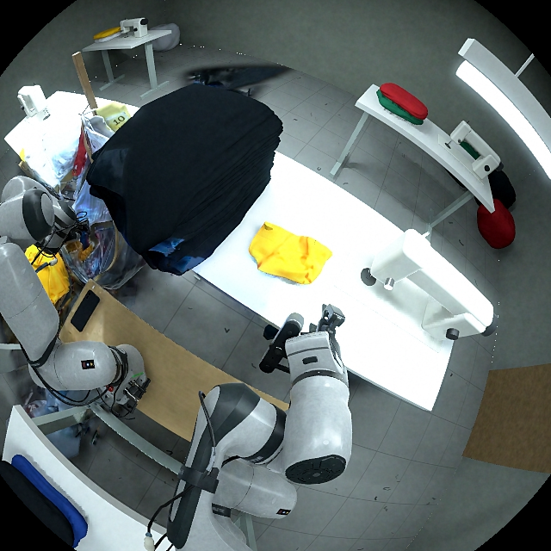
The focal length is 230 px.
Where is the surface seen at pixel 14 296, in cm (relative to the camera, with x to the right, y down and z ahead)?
(-42.6, 3.4, 20.7)

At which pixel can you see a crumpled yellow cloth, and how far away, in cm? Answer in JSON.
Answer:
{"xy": [284, 247], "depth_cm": 64.2}

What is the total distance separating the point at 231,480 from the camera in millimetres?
315

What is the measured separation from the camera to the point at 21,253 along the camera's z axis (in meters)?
0.232

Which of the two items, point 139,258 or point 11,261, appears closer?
point 11,261

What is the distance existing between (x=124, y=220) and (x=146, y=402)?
666 millimetres

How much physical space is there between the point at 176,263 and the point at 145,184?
24.7 centimetres

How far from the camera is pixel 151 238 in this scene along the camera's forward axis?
37.4 cm

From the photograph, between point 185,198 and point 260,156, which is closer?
point 185,198

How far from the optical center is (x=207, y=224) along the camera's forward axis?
527 millimetres

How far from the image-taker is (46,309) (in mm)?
279

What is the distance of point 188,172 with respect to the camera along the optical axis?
36.4 cm

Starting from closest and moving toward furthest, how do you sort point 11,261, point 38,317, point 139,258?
point 11,261 < point 38,317 < point 139,258

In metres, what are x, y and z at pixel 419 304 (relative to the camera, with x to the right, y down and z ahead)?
(0.498, 0.100, 0.700)

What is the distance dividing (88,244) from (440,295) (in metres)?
1.280

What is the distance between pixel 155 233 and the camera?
1.230 feet

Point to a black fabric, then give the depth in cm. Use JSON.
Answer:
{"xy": [173, 269], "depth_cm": 55.7}

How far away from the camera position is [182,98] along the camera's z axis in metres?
0.389

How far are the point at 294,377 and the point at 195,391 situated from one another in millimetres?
573
